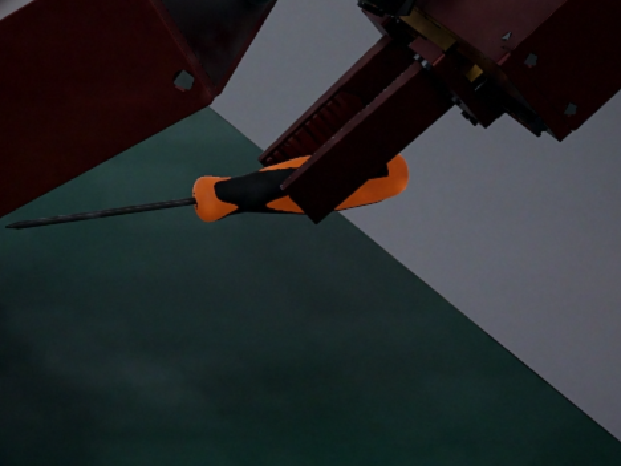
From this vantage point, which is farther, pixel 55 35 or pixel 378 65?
pixel 378 65

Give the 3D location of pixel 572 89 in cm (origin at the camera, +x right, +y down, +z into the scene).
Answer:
(9.6, -5.2, 60.8)

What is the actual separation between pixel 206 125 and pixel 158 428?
31.6 centimetres

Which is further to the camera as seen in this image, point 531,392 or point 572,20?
point 531,392

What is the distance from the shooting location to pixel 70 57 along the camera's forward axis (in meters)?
0.410

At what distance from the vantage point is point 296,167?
2.199ft

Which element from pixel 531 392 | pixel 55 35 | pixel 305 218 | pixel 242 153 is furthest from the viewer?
pixel 242 153

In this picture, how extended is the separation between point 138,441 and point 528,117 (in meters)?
0.185

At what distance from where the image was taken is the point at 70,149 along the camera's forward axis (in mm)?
419

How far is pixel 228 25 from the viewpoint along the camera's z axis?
44.4 centimetres

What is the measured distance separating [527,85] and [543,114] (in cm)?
1.4

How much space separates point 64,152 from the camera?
42.0 centimetres

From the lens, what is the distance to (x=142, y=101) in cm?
41.1

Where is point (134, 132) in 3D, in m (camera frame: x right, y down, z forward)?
(-0.044, -0.025, 0.415)

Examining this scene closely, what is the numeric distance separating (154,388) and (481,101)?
0.166 metres

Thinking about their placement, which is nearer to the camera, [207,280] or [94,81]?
[94,81]

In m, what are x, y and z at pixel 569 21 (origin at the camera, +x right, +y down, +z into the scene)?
(0.093, -0.076, 0.597)

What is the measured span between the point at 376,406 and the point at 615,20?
0.168 m

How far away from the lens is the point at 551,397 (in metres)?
0.645

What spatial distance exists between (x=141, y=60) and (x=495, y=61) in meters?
0.218

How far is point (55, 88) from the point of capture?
0.413 metres

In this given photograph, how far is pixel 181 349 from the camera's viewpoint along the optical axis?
0.660 meters

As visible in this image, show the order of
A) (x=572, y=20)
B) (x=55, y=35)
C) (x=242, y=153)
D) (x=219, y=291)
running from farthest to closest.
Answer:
(x=242, y=153), (x=219, y=291), (x=572, y=20), (x=55, y=35)
